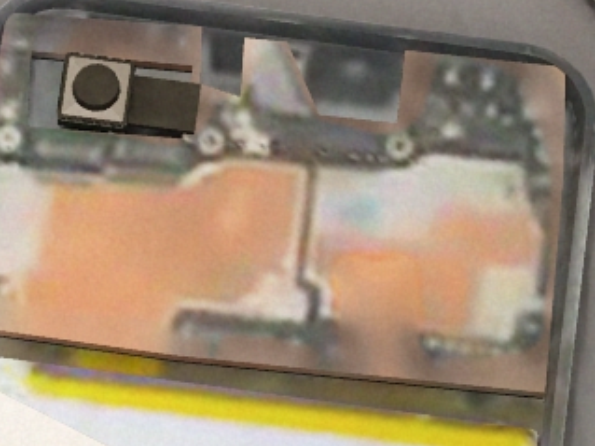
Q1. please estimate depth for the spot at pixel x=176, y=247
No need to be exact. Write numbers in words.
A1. Sixty-seven centimetres.

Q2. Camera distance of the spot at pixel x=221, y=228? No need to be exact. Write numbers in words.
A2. Sixty-seven centimetres.

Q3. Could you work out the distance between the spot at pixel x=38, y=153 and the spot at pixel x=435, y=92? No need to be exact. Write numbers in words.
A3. Five centimetres.

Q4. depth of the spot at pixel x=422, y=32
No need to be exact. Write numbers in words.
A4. Sixty-eight centimetres.

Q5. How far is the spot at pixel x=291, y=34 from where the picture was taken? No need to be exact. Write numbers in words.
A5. Sixty-eight centimetres.

